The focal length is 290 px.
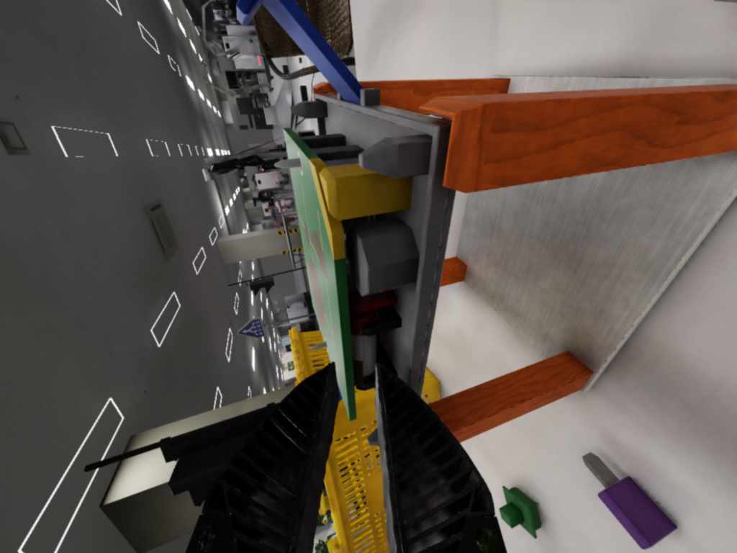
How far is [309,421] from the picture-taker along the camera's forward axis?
3.68 inches

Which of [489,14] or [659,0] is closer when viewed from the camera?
[659,0]

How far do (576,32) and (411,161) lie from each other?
16.8 cm

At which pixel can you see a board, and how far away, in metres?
(325, 230), 0.097 metres

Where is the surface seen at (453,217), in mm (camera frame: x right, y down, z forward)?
(87, -60, 293)

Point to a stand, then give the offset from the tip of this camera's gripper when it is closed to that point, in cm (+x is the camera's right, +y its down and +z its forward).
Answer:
[542, 189], offset (11.7, -10.1, 6.5)

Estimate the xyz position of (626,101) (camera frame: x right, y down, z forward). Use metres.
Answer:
(0.062, -0.042, 0.069)

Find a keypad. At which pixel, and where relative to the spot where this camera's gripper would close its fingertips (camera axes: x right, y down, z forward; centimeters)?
(404,256), offset (1.7, -5.1, -2.7)

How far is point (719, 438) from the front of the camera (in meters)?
0.134

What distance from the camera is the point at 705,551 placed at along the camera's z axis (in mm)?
149

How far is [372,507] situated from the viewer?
1.325 feet

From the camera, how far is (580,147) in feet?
0.237

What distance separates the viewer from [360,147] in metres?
0.124

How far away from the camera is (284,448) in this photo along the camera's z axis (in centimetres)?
8.7

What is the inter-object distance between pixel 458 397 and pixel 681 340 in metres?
0.111

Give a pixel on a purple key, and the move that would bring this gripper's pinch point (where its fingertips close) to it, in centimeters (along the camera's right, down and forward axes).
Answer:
(643,531), offset (15.5, 9.4, 3.6)

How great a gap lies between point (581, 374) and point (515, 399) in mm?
50

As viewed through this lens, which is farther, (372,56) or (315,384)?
(372,56)

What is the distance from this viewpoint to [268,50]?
4.727 ft

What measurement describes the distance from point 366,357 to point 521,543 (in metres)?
0.338

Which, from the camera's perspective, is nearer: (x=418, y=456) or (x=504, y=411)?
(x=418, y=456)

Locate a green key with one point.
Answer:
[517,503]
